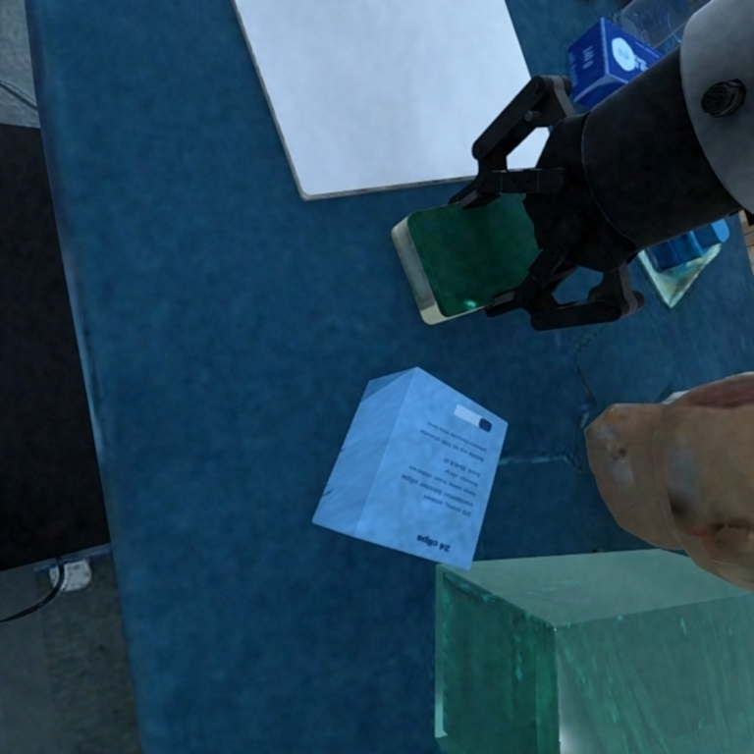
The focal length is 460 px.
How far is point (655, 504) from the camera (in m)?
0.326
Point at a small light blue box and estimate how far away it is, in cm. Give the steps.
Pixel: (407, 477)
Endpoints: (390, 547), (439, 380)
Size in the image = sqrt((439 - 390)^2 + (547 - 380)^2) = 174 px
Physical size ≈ 9.0 cm
Distance from the camera = focal length * physical size / size in the image = 460 * 9.0 / 174 = 23.8 cm
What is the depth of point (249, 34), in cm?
28.0
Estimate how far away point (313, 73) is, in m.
0.298
